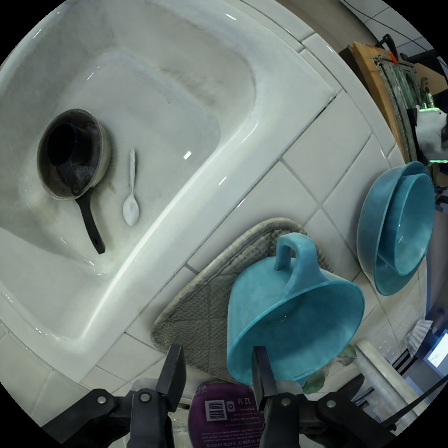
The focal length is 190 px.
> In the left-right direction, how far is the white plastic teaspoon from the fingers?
Left 160 mm.
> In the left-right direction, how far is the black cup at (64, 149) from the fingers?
Left 313 mm.
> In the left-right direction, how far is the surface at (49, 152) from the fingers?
Left 308 mm.
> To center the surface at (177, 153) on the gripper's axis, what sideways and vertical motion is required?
Left 78 mm and up 178 mm.
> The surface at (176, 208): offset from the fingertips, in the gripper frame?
Left 33 mm, up 85 mm and forward 57 mm.
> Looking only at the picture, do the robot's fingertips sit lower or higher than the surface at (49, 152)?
Lower.
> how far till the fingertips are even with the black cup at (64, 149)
190 mm.
